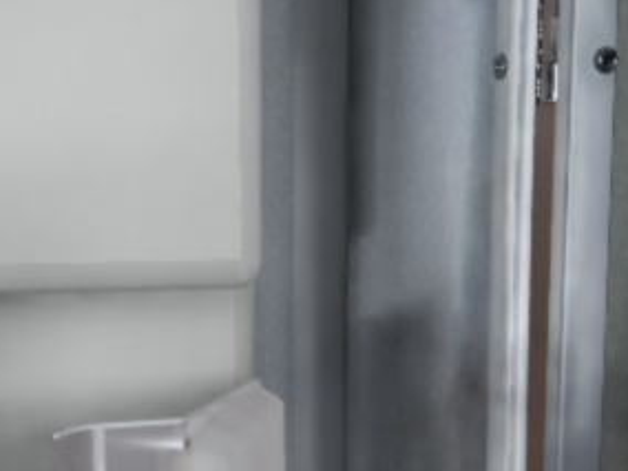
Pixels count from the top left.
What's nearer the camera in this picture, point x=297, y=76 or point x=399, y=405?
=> Point x=399, y=405 is in front.
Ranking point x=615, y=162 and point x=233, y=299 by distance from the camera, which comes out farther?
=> The more distant is point x=233, y=299.
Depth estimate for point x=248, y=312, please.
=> It's about 27.5 centimeters away.
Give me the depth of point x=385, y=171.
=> That's 29.7 centimeters.
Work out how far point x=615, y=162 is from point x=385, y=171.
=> Approximately 8.2 centimeters.
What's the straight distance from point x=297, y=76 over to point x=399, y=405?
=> About 10.0 centimeters apart.
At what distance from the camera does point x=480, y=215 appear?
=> It's about 24.2 centimeters away.
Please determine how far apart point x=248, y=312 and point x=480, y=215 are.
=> approx 6.3 centimeters
